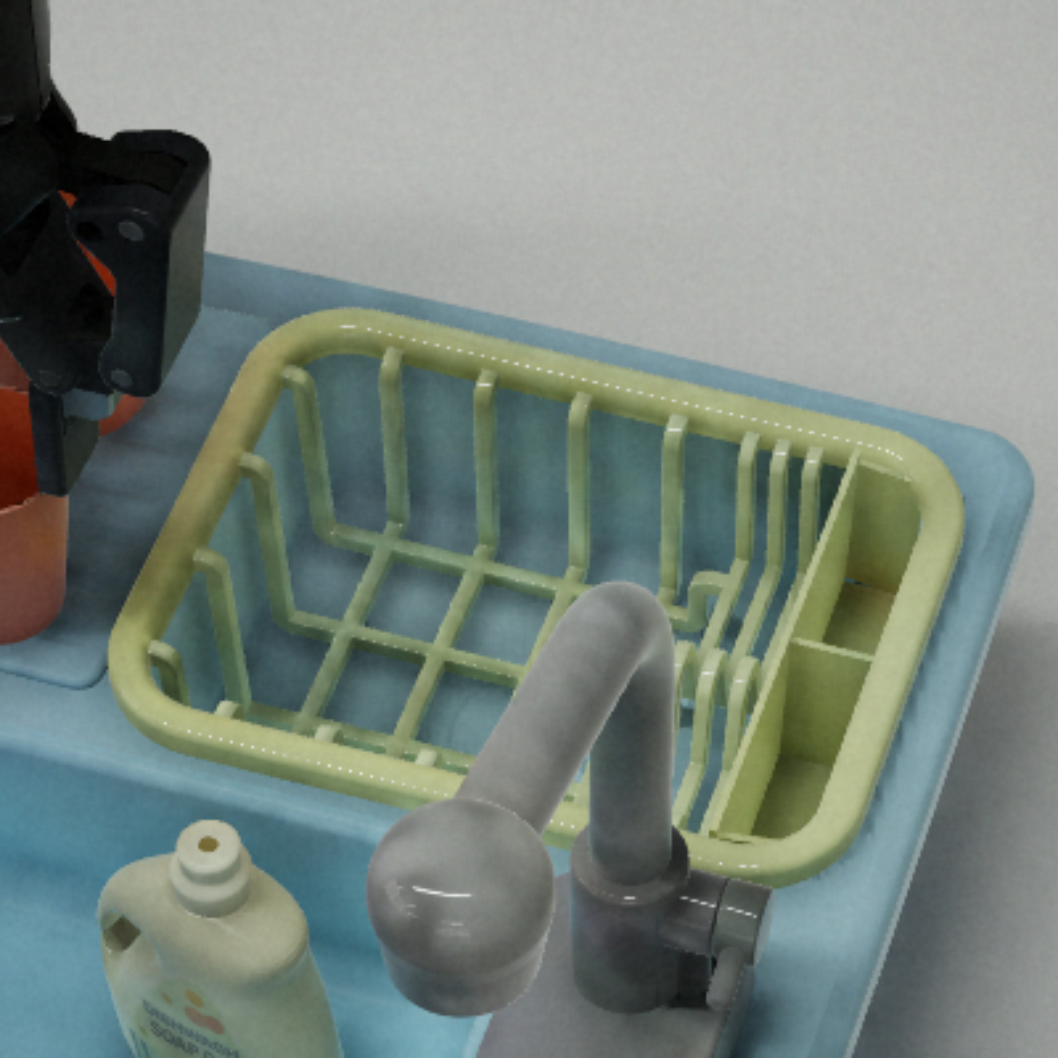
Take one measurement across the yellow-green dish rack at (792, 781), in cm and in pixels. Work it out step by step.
Physical size ≈ 18.4 cm
Edge pixels: (171, 508), (915, 681)
Apparent size = √((915 - 171)² + (681 - 508)²) = 764 px
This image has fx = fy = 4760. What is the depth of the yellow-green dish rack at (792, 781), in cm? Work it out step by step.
Distance = focal length × physical size / apparent size = 4760 × 18.4 / 764 = 114.6 cm
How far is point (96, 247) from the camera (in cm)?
100.5
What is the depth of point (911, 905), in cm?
119.9
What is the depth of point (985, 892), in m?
1.202
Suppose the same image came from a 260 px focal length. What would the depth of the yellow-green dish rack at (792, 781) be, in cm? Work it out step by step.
Distance = focal length × physical size / apparent size = 260 × 18.4 / 764 = 6.3 cm
